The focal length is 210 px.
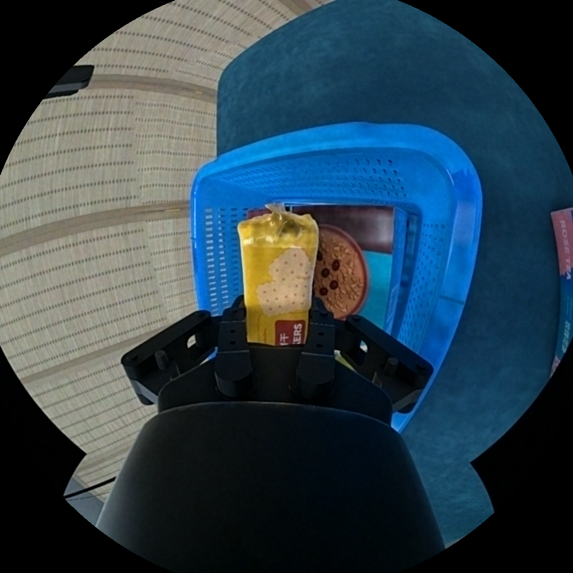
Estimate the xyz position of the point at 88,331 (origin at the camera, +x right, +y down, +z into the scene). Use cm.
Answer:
(-74.8, 17.0, 53.9)

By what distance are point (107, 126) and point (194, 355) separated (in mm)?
834

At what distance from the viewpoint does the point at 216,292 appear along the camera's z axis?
0.871 ft

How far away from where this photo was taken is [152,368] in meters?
0.07

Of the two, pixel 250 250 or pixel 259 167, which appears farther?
pixel 259 167

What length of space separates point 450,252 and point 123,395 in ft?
3.63

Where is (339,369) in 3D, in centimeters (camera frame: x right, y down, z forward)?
(2.0, 3.2, 7.5)

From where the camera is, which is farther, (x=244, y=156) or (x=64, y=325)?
(x=64, y=325)

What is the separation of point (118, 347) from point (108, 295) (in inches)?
8.71

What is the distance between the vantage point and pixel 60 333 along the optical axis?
44.1cm

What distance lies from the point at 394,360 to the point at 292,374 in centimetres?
4.3

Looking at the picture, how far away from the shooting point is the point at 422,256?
5.63 inches

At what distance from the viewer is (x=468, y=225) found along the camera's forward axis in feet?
0.22

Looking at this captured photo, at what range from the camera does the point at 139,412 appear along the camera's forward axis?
70.9 cm

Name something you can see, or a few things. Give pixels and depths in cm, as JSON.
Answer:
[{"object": "yellow snack pack", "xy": [287, 238], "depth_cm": 10.8}]

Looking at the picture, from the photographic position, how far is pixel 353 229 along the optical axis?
15.4 cm

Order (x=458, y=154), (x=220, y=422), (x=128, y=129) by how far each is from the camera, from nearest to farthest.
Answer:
(x=220, y=422), (x=458, y=154), (x=128, y=129)

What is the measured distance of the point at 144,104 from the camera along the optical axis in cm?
42.9
